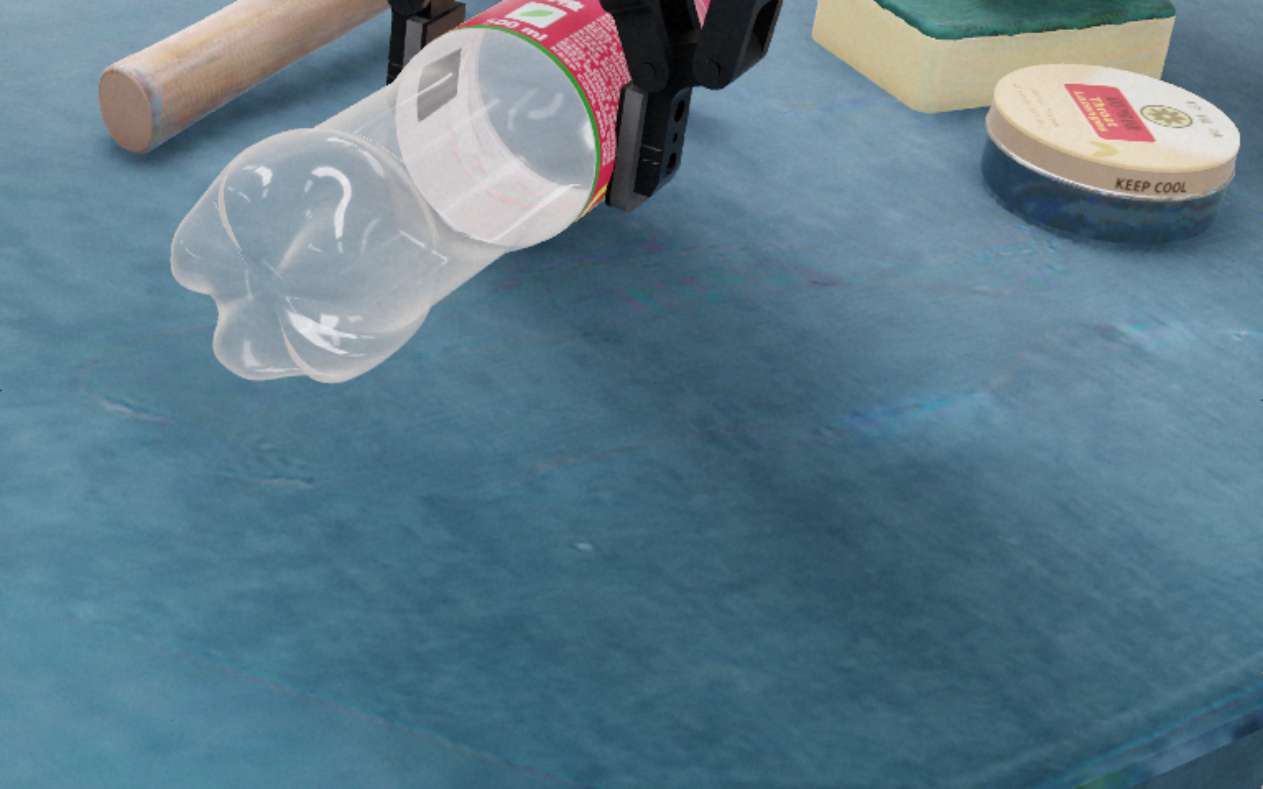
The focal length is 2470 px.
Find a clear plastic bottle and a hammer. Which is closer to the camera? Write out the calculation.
Clear plastic bottle: at (339, 249), depth ≈ 57.2 cm
Hammer: at (181, 69), depth ≈ 70.5 cm
Depths: 57.2 < 70.5
Answer: clear plastic bottle
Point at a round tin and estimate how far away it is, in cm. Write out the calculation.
Location: (1043, 201)
Edge pixels: (981, 172), (1211, 226)
Span in pixels = √((1211 − 981)² + (226 − 172)²) = 236 px
True span ≈ 7.2 cm
Depth = focal length × true span / span in pixels = 2470 × 7.2 / 236 = 75.4 cm
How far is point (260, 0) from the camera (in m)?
0.735
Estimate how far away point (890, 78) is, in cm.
82.2
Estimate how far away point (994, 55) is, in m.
0.816
